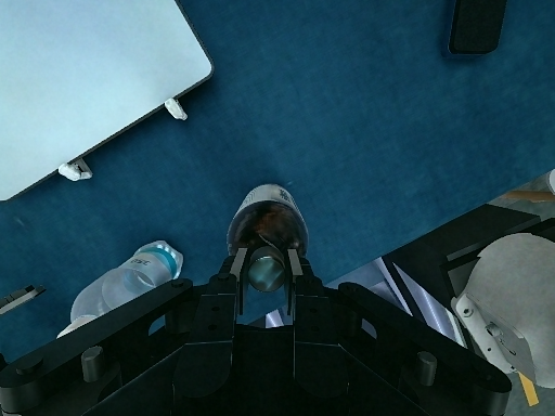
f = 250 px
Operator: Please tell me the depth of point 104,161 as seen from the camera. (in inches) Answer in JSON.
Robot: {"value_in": 12.7}
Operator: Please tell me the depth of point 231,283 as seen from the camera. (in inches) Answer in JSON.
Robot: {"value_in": 4.3}
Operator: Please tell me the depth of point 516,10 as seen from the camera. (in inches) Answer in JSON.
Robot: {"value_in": 11.8}
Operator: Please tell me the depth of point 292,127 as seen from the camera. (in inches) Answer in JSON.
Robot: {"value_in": 12.6}
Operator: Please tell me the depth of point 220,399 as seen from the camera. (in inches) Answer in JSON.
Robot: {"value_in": 2.1}
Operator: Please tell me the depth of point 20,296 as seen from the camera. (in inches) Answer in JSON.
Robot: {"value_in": 9.4}
